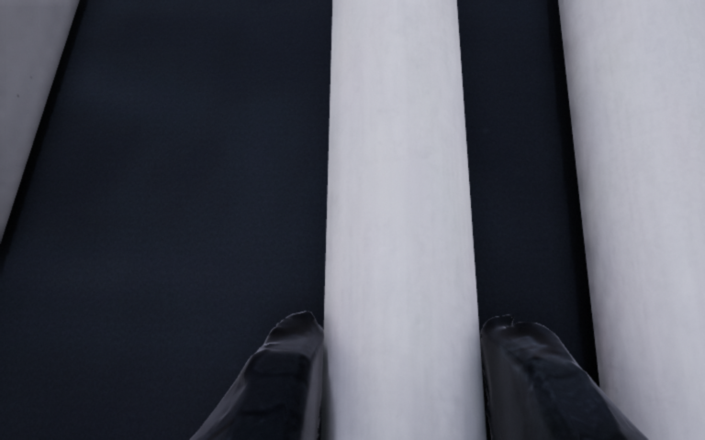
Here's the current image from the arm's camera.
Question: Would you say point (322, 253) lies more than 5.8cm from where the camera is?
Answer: Yes

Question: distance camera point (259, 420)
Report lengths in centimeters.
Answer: 6.3cm

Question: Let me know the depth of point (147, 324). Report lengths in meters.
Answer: 0.134m

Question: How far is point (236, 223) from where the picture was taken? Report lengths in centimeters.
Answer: 14.5cm

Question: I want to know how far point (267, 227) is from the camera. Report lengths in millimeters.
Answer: 144mm

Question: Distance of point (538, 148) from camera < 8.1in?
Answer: Yes

